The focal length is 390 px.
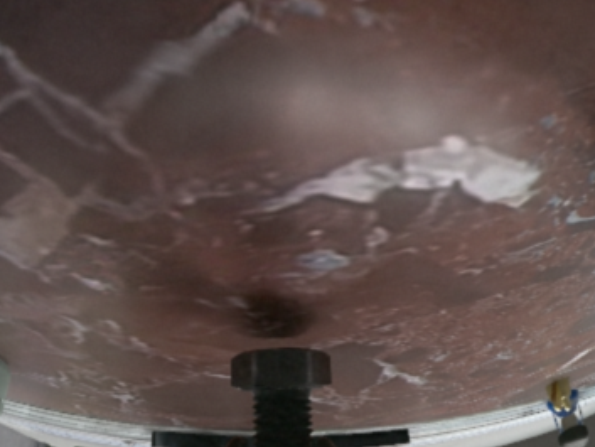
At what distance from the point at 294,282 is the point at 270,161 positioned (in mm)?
37

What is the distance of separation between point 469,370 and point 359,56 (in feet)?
0.534

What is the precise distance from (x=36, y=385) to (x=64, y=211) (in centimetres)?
16.5

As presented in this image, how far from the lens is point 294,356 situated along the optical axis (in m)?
0.089

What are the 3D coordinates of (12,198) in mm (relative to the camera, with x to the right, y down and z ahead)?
(-56, -5, 61)

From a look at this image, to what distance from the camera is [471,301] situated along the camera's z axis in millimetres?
104

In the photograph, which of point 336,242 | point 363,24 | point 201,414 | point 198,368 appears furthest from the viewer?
point 201,414

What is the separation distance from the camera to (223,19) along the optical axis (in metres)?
0.042

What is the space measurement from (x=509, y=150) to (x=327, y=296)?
54 mm

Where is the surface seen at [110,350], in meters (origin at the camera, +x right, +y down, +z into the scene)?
(-0.065, 0.044, 0.118)

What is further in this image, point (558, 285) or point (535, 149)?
point (558, 285)

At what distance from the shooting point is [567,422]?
0.884ft

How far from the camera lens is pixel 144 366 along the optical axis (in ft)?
0.428

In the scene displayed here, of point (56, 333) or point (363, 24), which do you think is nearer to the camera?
point (363, 24)

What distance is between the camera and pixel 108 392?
16.1 centimetres

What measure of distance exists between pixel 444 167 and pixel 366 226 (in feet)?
0.063

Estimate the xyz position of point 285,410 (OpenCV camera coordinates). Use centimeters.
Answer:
(-0.2, 4.6, 8.6)

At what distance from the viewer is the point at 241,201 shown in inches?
2.63

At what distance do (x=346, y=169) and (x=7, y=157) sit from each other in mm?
60

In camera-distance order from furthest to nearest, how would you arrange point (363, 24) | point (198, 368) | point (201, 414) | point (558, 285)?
point (201, 414)
point (198, 368)
point (558, 285)
point (363, 24)

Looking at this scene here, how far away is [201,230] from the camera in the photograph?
7.2 centimetres

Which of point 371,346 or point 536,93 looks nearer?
point 536,93

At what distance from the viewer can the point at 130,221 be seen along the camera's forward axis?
0.069 meters
